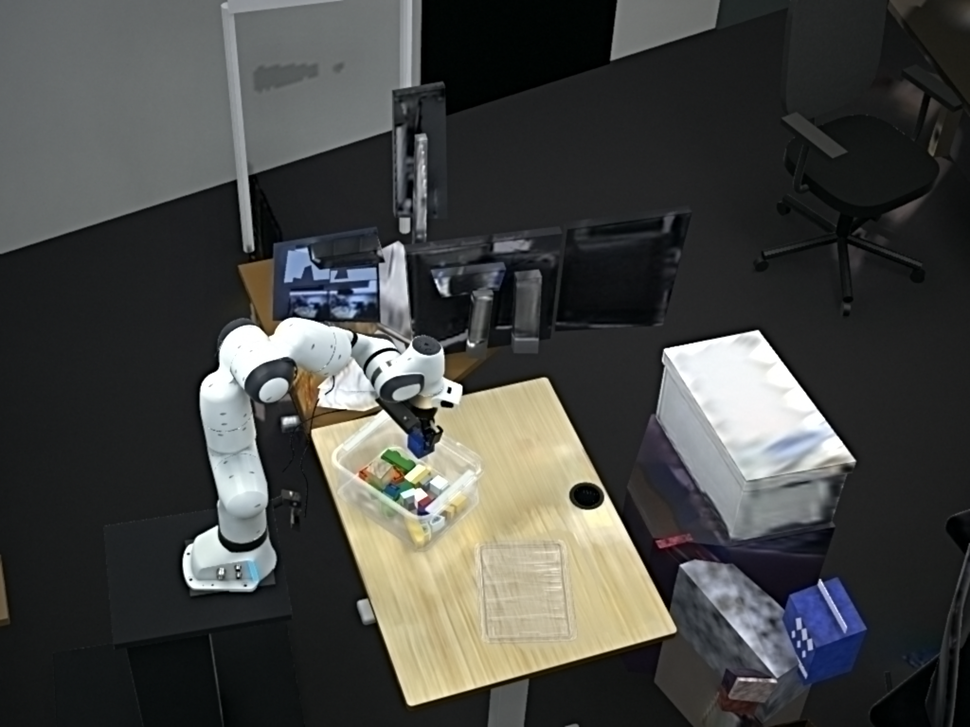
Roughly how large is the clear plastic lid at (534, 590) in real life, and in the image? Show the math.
Real size ≈ 23.3 cm
Edges: (477, 595), (571, 588)
Size in pixels = √((571 - 477)² + (595 - 588)²) = 94 px
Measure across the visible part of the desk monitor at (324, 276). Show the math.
Real size ≈ 28.9 cm
Edges: (272, 276), (378, 276)
Size in pixels = 378 - 272 = 106 px
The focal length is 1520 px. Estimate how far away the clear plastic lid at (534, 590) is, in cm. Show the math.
Distance from the camera = focal length × real size / size in pixels = 1520 × 23.3 / 94 = 376.8 cm
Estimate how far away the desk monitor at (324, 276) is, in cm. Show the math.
Distance from the camera = focal length × real size / size in pixels = 1520 × 28.9 / 106 = 414.4 cm
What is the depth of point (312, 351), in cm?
329.7
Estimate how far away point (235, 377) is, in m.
3.27
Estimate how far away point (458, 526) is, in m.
3.85
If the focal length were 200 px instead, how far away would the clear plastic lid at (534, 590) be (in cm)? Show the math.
Distance from the camera = focal length × real size / size in pixels = 200 × 23.3 / 94 = 49.6 cm
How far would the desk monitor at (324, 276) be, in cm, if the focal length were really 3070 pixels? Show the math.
Distance from the camera = focal length × real size / size in pixels = 3070 × 28.9 / 106 = 837.0 cm
